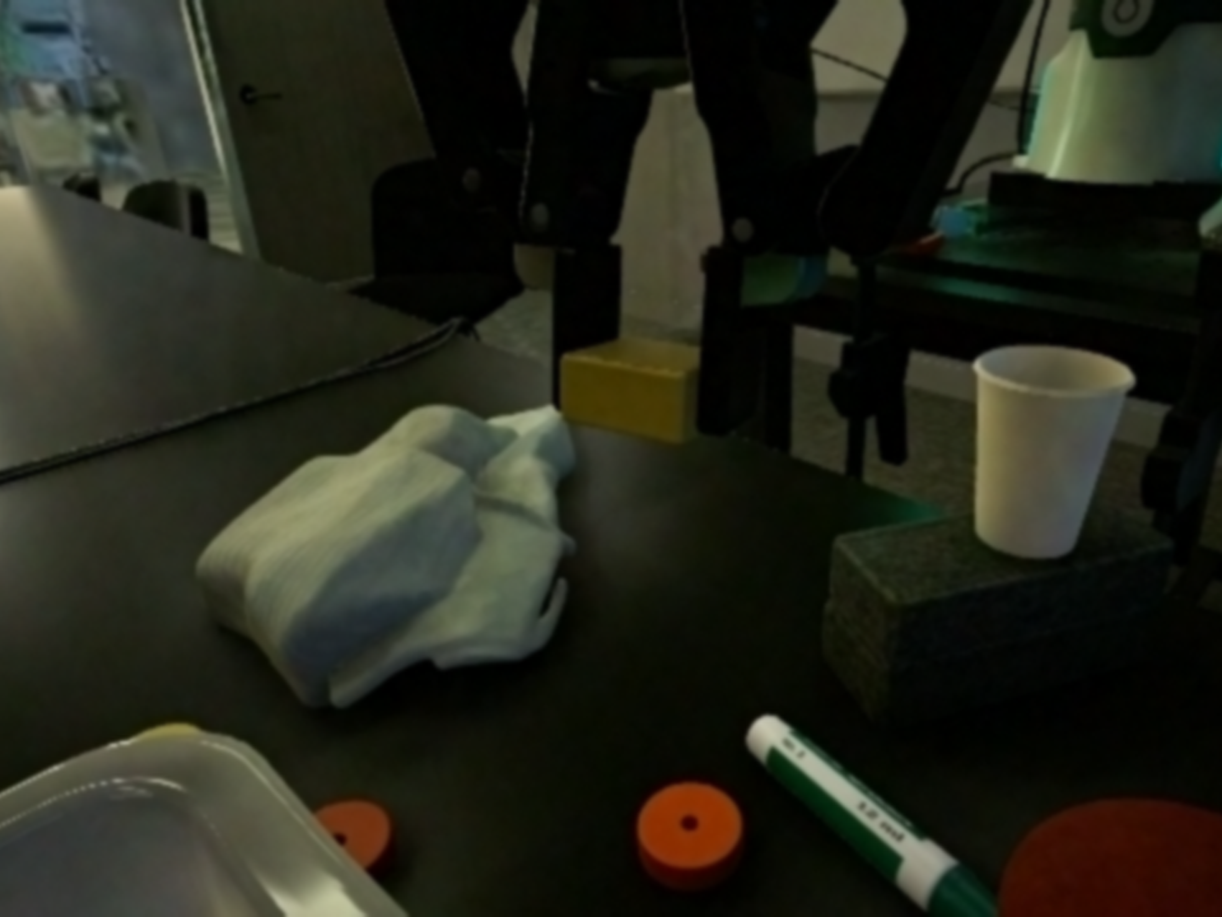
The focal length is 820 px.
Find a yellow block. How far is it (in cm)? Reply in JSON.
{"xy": [650, 406], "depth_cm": 17.6}
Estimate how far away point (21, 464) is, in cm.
56.3
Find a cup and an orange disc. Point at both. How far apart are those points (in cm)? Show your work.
Cup: pixel (1052, 454), depth ≈ 29.6 cm
Orange disc: pixel (681, 816), depth ≈ 27.4 cm
Gap in the image plane ≈ 18.1 cm
Depth gap = 29.6 - 27.4 = 2.2 cm
Distance = sqrt(gap in the image plane^2 + depth gap^2) = sqrt(18.1^2 + 2.2^2) = 18.2 cm
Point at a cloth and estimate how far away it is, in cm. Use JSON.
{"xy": [383, 566], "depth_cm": 33.7}
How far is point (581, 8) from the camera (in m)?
0.157
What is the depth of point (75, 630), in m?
0.398
